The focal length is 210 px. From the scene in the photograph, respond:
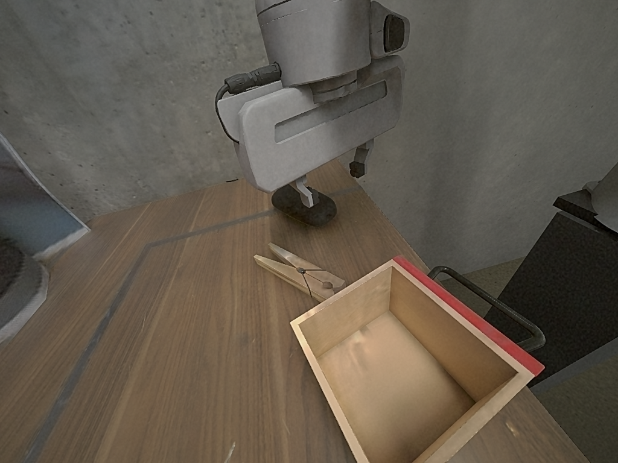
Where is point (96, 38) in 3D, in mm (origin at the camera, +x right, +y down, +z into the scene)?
(-427, -387, 431)

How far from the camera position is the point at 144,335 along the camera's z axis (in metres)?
0.297

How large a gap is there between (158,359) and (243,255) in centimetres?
17.9

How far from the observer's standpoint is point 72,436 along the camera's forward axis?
22.2 cm

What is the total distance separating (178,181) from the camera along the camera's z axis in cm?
62.3

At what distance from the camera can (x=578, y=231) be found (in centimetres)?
30.8

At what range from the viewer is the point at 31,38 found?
1.361 feet

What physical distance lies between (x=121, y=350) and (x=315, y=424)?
10.77 inches

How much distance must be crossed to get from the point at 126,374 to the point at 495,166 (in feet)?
3.796

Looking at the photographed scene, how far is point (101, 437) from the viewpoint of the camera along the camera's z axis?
0.217 m

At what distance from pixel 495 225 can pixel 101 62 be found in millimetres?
1479

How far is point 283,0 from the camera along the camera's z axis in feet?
0.459

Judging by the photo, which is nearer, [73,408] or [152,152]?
[73,408]

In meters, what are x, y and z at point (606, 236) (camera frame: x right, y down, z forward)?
(0.391, 0.007, 0.282)

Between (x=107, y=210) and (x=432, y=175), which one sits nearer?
(x=107, y=210)

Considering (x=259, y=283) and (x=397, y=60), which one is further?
(x=259, y=283)

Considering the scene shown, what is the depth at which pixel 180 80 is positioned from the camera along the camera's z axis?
49.3 centimetres

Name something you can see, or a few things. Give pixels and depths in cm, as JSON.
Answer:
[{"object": "red fronted drawer", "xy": [393, 388], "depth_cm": 20.1}]
